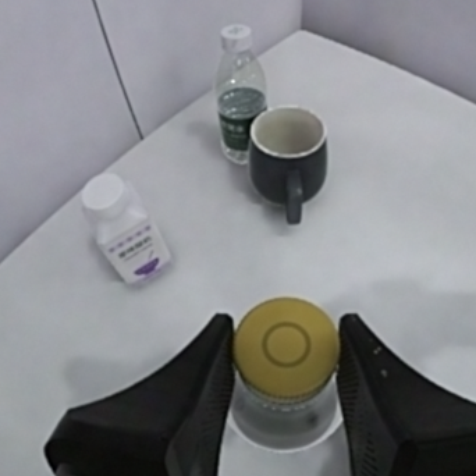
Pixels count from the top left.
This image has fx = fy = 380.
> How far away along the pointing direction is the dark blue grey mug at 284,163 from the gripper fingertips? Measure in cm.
About 27.3 cm
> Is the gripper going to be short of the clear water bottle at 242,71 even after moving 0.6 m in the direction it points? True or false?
False
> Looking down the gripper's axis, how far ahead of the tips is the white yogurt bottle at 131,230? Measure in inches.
About 7.7 in
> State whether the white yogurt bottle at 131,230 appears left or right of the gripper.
Left
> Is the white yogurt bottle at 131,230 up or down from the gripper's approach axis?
Down
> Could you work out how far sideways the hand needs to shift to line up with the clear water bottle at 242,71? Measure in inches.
1.8 in to the left
